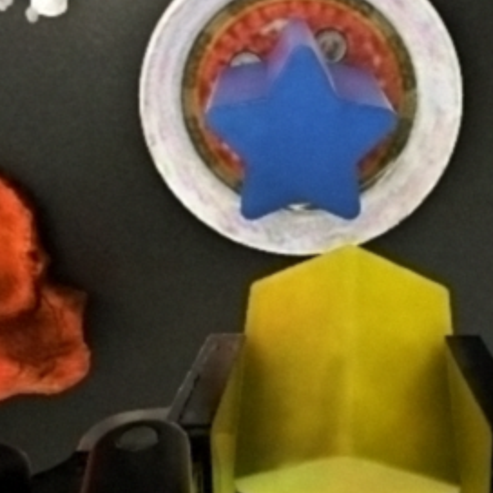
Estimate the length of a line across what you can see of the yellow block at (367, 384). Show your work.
True span ≈ 3.7 cm
Edges: (242, 380), (449, 387)
Span in the image = √((449 - 242)² + (387 - 380)²) = 207 px
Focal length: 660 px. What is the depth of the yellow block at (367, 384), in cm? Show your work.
Distance from the camera = focal length · true span / span in the image = 660 · 3.7 / 207 = 11.8 cm
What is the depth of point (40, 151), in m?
0.19
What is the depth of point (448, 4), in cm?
18.2
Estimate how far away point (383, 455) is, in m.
0.10
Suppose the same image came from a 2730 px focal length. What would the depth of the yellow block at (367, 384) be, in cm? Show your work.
Distance from the camera = focal length · true span / span in the image = 2730 · 3.7 / 207 = 48.8 cm
